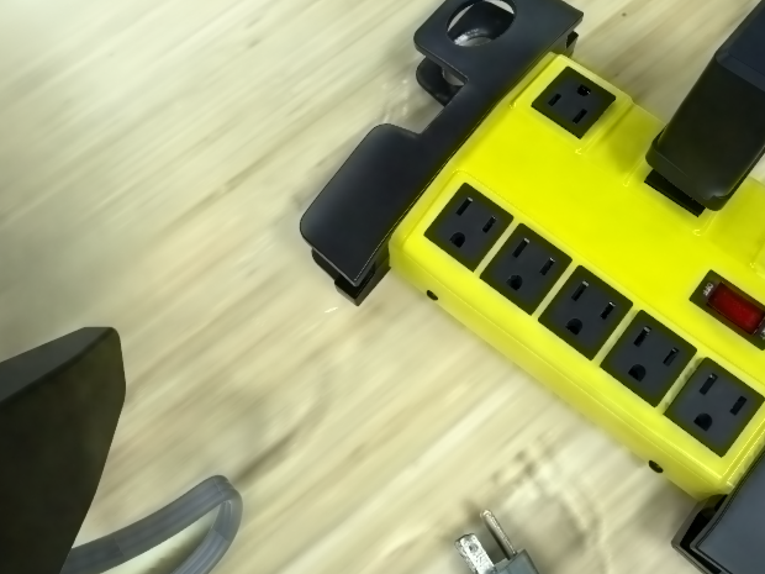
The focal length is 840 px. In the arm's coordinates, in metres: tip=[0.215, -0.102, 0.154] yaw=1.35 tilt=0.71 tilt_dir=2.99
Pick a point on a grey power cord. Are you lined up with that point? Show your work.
Grey power cord: at (215, 544)
Where the gripper would land if lowered straight down: (448, 491)
Offset right in the image ≈ -0.090 m
Offset up in the image ≈ -0.020 m
Image right, in the arm's axes = (cos(yaw), sin(yaw)) = (cos(1.35), sin(1.35)) = (0.219, 0.976)
Image up, in the arm's axes = (-sin(yaw), cos(yaw)) = (-0.976, 0.219)
Move = offset right × image right + offset up × image up = -0.090 × (0.219, 0.976) + (-0.020) × (-0.976, 0.219) = (0.000, -0.092) m
Target = tip + move = (0.215, -0.102) + (0.000, -0.092) = (0.215, -0.194) m
Length of the move = √(0.000² + (-0.092)²) = 0.092 m
Lined up (within 0.02 m)? 0.092 ≥ 0.02, so no
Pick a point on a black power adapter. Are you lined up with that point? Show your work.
Black power adapter: at (748, 101)
Where the gripper would land if lowered straight down: (448, 491)
Offset right in the image ≈ 0.103 m
Offset up in the image ≈ 0.116 m
Image right, in the arm's axes = (cos(yaw), sin(yaw)) = (cos(1.35), sin(1.35)) = (0.219, 0.976)
Image up, in the arm's axes = (-sin(yaw), cos(yaw)) = (-0.976, 0.219)
Move = offset right × image right + offset up × image up = 0.103 × (0.219, 0.976) + 0.116 × (-0.976, 0.219) = (-0.091, 0.126) m
Target = tip + move = (0.215, -0.102) + (-0.091, 0.126) = (0.124, 0.024) m
Length of the move = √((-0.091)² + 0.126²) = 0.155 m
Lined up (within 0.02 m)? 0.155 ≥ 0.02, so no
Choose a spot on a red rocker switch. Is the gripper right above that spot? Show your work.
Red rocker switch: at (737, 314)
Where the gripper would land if lowered straight down: (448, 491)
Offset right in the image ≈ 0.111 m
Offset up in the image ≈ 0.060 m
Image right, in the arm's axes = (cos(yaw), sin(yaw)) = (cos(1.35), sin(1.35)) = (0.219, 0.976)
Image up, in the arm's axes = (-sin(yaw), cos(yaw)) = (-0.976, 0.219)
Move = offset right × image right + offset up × image up = 0.111 × (0.219, 0.976) + 0.060 × (-0.976, 0.219) = (-0.034, 0.121) m
Target = tip + move = (0.215, -0.102) + (-0.034, 0.121) = (0.181, 0.019) m
Length of the move = √((-0.034)² + 0.121²) = 0.126 m
Lined up (within 0.02 m)? 0.126 ≥ 0.02, so no
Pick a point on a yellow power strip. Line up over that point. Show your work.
Yellow power strip: at (613, 240)
Where the gripper would land if lowered straight down: (448, 491)
Offset right in the image ≈ 0.068 m
Offset up in the image ≈ 0.091 m
Image right, in the arm's axes = (cos(yaw), sin(yaw)) = (cos(1.35), sin(1.35)) = (0.219, 0.976)
Image up, in the arm's axes = (-sin(yaw), cos(yaw)) = (-0.976, 0.219)
Move = offset right × image right + offset up × image up = 0.068 × (0.219, 0.976) + 0.091 × (-0.976, 0.219) = (-0.074, 0.086) m
Target = tip + move = (0.215, -0.102) + (-0.074, 0.086) = (0.141, -0.016) m
Length of the move = √((-0.074)² + 0.086²) = 0.113 m
Lined up before the move (within 0.02 m)? 0.113 ≥ 0.02, so no
